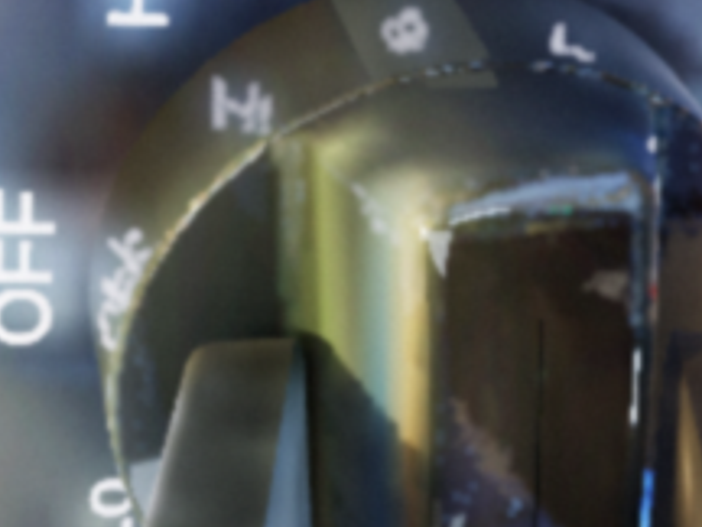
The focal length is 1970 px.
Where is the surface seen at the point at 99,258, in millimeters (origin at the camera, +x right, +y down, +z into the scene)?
(-18, 0, 142)

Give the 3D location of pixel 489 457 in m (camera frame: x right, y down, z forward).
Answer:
(0.008, 0.012, 0.120)

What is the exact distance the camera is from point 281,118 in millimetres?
127

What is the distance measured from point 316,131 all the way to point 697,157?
0.027 meters

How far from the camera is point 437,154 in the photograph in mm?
118

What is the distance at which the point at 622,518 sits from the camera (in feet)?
0.409

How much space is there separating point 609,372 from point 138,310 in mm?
32

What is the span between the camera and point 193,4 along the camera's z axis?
0.461ft

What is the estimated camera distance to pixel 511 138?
0.119m

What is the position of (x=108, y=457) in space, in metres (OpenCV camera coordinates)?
(-0.019, 0.016, 0.158)

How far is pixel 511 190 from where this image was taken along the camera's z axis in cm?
11.5

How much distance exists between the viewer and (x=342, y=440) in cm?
13.1

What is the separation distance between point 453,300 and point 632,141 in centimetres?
1.6

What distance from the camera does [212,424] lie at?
117mm

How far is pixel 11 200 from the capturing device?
0.145 metres
